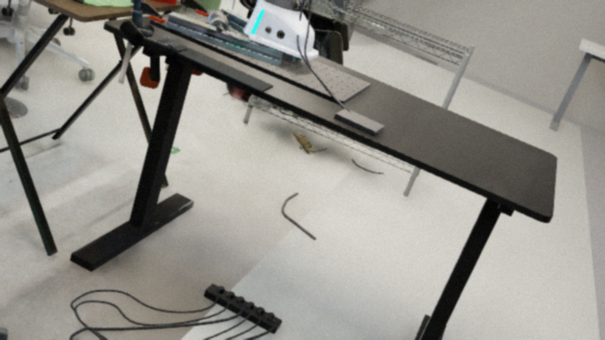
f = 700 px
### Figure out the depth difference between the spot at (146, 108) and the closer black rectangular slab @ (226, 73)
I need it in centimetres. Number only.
156

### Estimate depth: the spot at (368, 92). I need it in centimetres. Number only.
204

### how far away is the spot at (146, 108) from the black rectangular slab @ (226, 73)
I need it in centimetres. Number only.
166

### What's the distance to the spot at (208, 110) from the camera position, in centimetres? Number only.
355

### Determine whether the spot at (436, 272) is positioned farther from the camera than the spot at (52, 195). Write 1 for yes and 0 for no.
1

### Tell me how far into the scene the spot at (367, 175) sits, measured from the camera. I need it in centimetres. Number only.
348

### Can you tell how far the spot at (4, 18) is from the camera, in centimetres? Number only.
375

